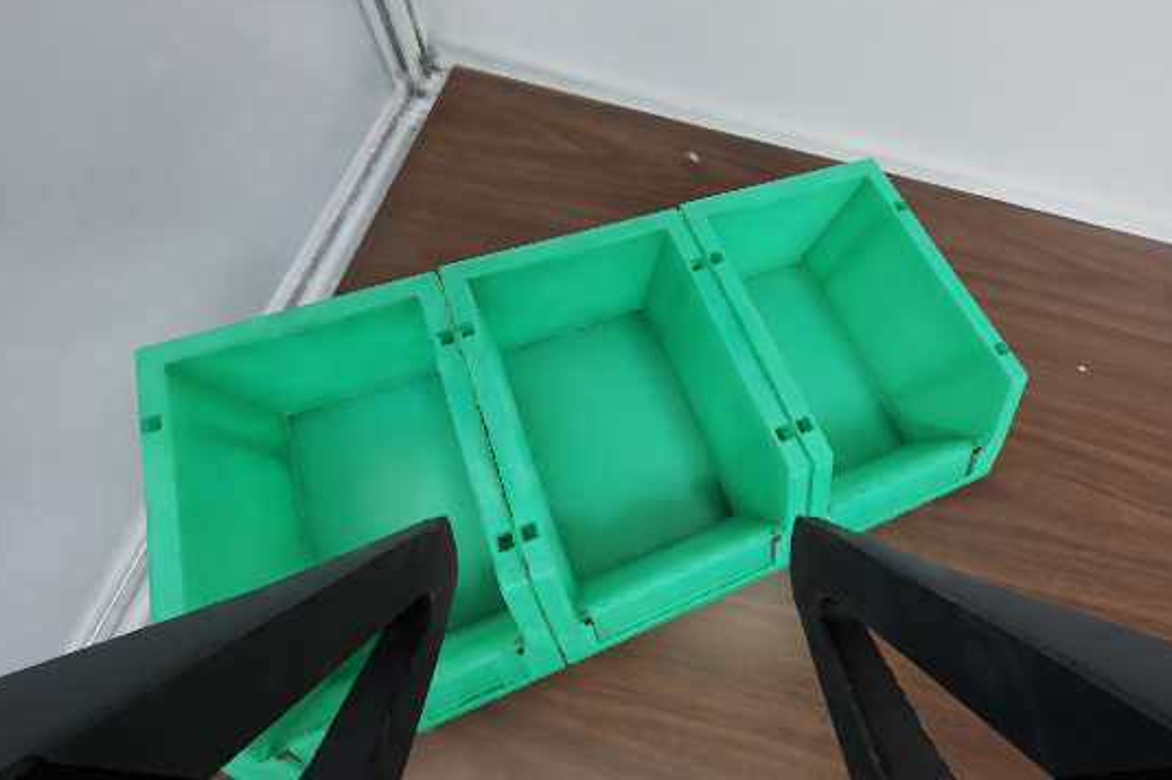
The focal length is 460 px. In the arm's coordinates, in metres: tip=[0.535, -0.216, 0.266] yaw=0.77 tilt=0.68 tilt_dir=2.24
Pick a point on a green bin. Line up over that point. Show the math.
Green bin: at (932, 366)
Spot straight below the gripper: (595, 549)
Error right in the image ≈ 0.180 m
Error up in the image ≈ 0.094 m
Image right, in the arm's axes = (cos(yaw), sin(yaw)) = (cos(0.77), sin(0.77)) = (0.718, 0.696)
Image up, in the arm's axes = (-sin(yaw), cos(yaw)) = (-0.696, 0.718)
Move = error right × image right + error up × image up = 0.180 × (0.718, 0.696) + 0.094 × (-0.696, 0.718) = (0.064, 0.193) m
Goal = tip + move = (0.535, -0.216) + (0.064, 0.193) = (0.599, -0.023) m
Length of the move = √(0.064² + 0.193²) = 0.203 m
Already lined up (within 0.02 m)? 0.203 ≥ 0.02, so no
